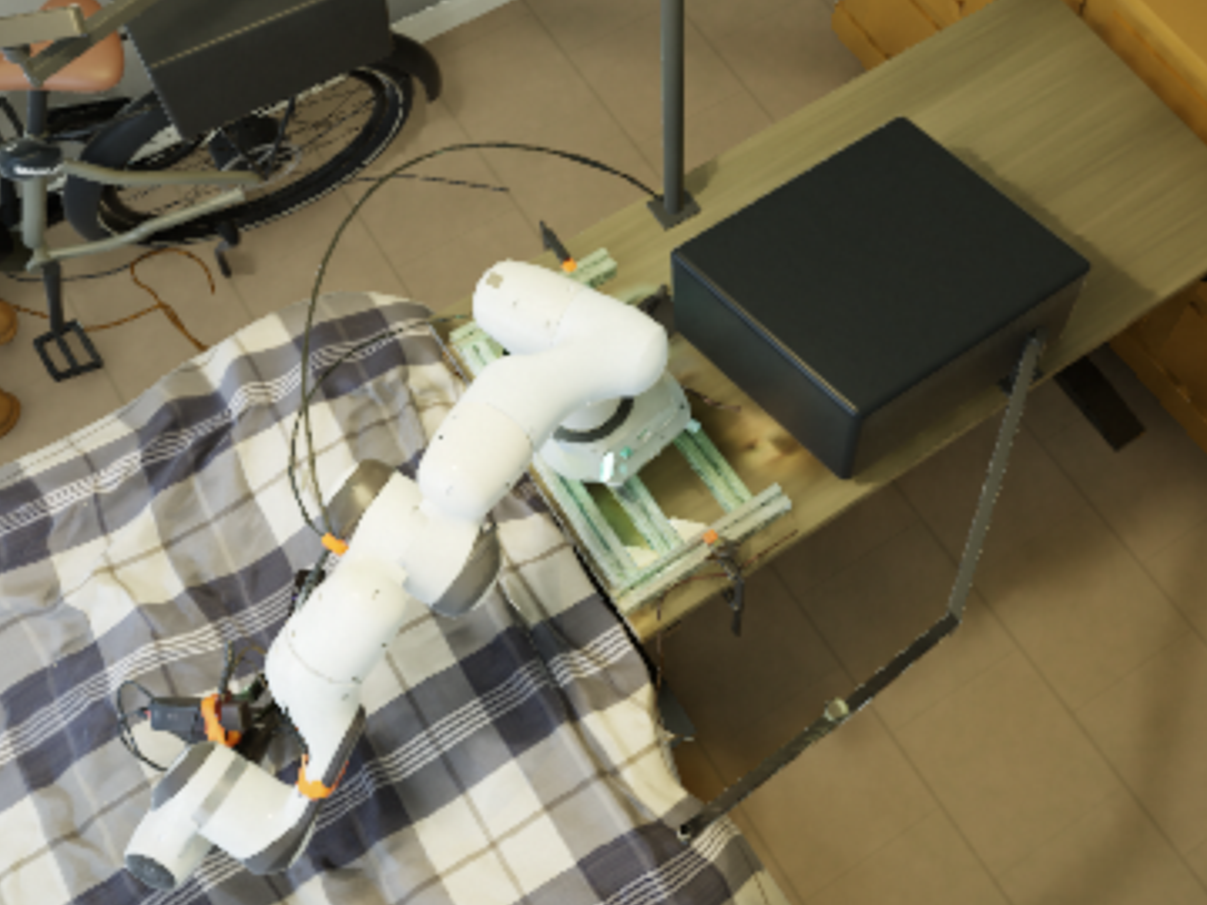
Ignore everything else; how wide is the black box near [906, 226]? 0.5 m.
